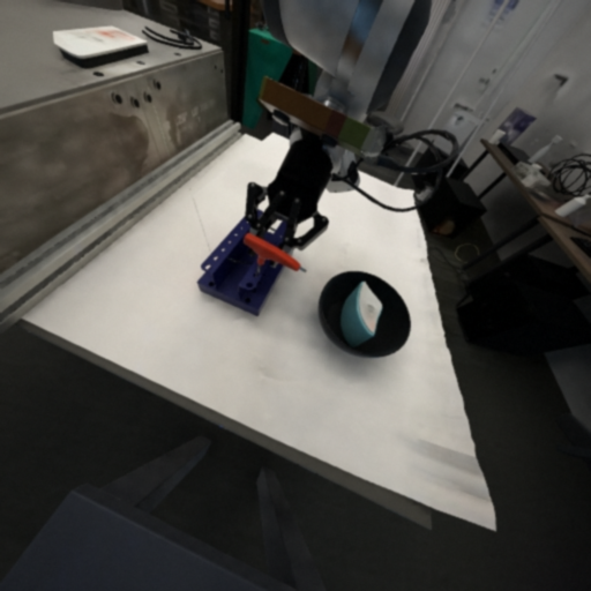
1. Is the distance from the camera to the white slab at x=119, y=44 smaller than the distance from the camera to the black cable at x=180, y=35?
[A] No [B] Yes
B
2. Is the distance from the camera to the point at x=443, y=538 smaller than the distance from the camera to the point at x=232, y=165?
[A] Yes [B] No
B
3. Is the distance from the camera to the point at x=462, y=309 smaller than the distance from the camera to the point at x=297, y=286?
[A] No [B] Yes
A
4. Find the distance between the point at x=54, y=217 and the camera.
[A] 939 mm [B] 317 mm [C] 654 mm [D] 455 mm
B
